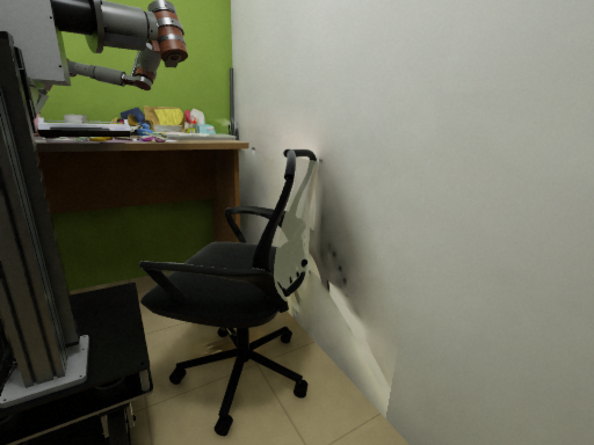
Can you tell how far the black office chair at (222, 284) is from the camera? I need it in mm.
approx. 1081 millimetres
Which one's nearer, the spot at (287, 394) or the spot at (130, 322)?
the spot at (130, 322)
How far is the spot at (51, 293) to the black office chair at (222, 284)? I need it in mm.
approx. 471 millimetres
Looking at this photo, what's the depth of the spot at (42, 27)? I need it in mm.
approx. 724 millimetres
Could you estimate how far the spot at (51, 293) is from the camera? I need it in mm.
approx. 783 millimetres
